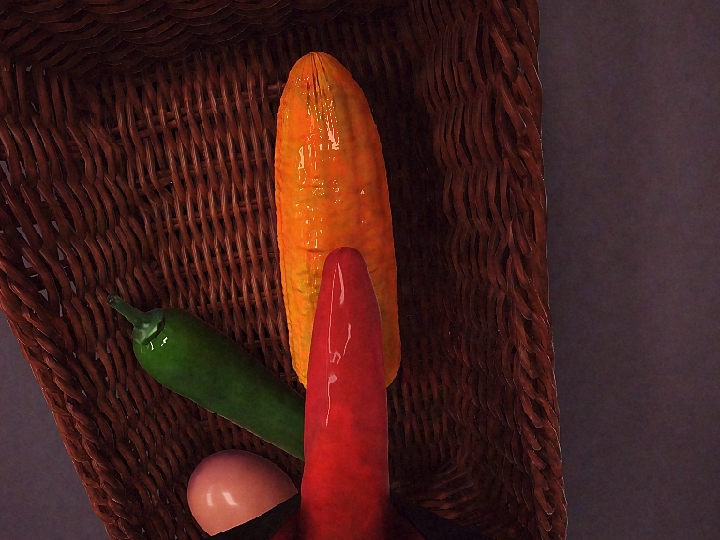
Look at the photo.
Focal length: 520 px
The camera is separated from the point at <508, 222> by 19 centimeters.
In camera coordinates, the green chili pepper @ <204, 381> has a depth of 22 centimeters.
Seen from the camera, the red produce @ <336, 457> lies at a depth of 16 centimeters.
Measured point to point, the red produce @ <336, 457> and the green chili pepper @ <204, 381> are 9 centimeters apart.
The camera is separated from the point at <633, 6> by 22 centimeters.
The distance between the lens and the point at <46, 511> is 29 centimeters.
